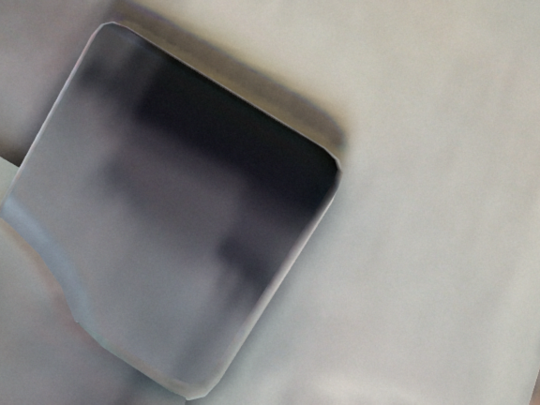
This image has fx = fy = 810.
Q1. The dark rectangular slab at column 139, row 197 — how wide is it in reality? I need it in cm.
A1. 6.1 centimeters

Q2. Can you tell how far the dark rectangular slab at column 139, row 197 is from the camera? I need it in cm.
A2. 17.0 centimeters

